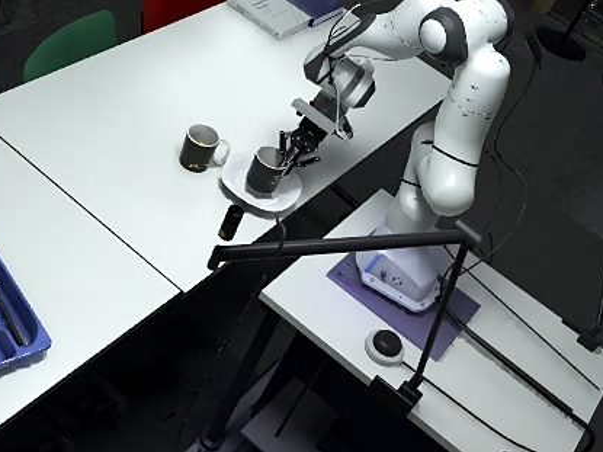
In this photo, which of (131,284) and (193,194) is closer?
(131,284)

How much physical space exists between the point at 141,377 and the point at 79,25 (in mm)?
1072

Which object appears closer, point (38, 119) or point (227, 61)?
point (38, 119)

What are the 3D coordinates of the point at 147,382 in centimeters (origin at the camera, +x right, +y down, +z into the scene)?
(-46.9, 47.8, 267.4)

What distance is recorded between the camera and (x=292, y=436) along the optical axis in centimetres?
236.2

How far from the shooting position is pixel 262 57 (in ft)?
9.145

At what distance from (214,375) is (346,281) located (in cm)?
80.9

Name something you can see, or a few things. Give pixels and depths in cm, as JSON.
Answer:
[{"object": "mug", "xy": [265, 179], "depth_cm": 224.2}, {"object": "white book", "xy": [268, 16], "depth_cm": 290.3}]

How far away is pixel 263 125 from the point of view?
2537 millimetres

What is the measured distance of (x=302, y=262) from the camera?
217.0 centimetres

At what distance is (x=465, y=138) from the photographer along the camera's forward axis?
73.67 inches

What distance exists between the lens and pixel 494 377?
2129 millimetres

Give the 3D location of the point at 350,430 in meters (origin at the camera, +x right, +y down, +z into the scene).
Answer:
(0.128, 0.534, 2.332)

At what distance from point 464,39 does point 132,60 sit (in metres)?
1.134

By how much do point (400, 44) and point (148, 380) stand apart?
1.339 m

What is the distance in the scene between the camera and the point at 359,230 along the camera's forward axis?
7.647 feet

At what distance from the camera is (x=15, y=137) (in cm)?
214.4

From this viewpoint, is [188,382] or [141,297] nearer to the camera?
[141,297]
